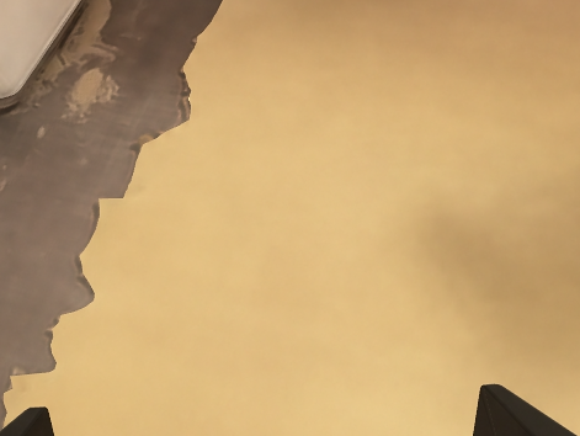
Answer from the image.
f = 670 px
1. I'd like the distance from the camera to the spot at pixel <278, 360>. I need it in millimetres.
Around 215 mm.
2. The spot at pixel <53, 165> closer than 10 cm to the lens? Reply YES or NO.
NO.
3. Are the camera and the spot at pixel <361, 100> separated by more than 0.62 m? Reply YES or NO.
NO.
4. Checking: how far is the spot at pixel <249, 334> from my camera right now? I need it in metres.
0.22 m.
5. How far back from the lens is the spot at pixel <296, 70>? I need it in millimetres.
263 mm or so.
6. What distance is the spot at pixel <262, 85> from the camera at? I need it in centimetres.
Its depth is about 26 cm.
